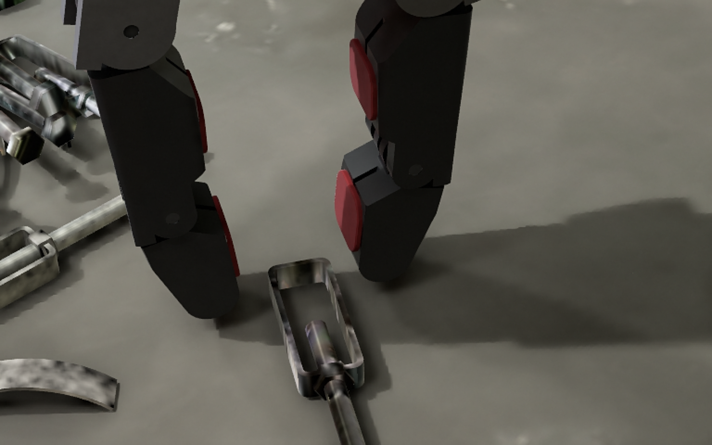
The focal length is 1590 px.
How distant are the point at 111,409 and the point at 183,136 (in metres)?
0.127

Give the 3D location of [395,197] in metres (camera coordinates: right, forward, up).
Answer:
(0.017, 0.697, 0.011)

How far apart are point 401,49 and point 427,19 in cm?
1.7

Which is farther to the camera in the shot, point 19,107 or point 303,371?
point 19,107

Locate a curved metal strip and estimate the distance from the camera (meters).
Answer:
(13, 374), 0.679 meters

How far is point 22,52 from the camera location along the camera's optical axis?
88.6cm

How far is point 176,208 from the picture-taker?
2.179 feet

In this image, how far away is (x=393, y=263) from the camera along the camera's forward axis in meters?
0.722

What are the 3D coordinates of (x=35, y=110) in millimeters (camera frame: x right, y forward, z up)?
(-156, 776, 54)

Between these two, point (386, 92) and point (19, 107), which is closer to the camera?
point (386, 92)

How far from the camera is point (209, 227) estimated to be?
2.244 ft

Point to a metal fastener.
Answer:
(28, 85)

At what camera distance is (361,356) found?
0.684m

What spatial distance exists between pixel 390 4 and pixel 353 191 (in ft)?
0.301

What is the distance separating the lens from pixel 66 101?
83.3 centimetres

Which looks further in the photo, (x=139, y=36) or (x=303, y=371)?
(x=303, y=371)

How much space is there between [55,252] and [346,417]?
0.172m

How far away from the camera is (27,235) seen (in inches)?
29.69

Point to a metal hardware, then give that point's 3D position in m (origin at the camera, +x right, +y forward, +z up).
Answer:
(334, 383), at (-0.009, 0.675, -0.068)

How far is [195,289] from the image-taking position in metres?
0.698
